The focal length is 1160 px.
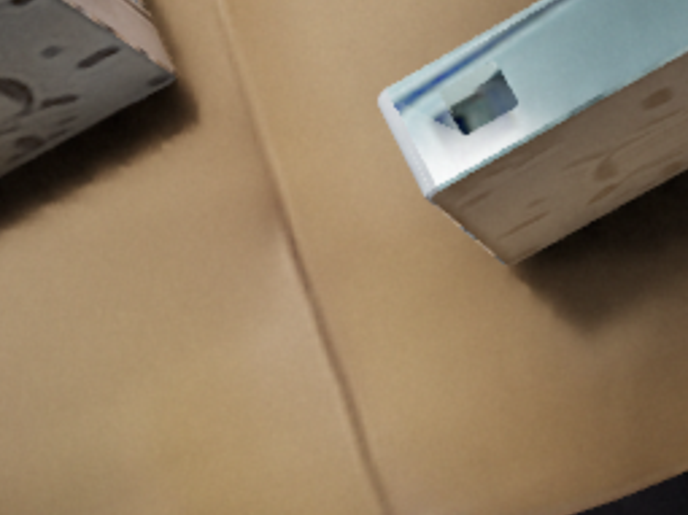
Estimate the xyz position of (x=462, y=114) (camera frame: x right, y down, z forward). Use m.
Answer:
(0.021, -0.025, 0.200)

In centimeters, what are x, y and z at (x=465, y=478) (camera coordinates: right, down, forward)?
(2.8, 5.1, 27.0)

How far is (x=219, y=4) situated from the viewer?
30.8cm

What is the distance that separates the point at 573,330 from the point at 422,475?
4.9cm

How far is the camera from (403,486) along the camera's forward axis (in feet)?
0.899

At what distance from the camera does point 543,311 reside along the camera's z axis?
0.270 metres

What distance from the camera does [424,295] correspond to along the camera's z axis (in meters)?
0.279

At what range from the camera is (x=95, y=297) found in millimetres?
305

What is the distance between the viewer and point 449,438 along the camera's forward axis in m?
0.272

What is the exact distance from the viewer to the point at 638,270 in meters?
0.265

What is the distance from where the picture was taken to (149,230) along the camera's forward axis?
30.3 cm

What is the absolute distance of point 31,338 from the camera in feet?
1.013

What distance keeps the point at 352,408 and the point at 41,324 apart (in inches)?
3.43

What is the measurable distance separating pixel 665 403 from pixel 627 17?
0.105 meters

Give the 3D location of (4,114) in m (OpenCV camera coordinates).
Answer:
(-0.083, -0.035, 0.288)

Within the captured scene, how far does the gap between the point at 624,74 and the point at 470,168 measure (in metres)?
0.030
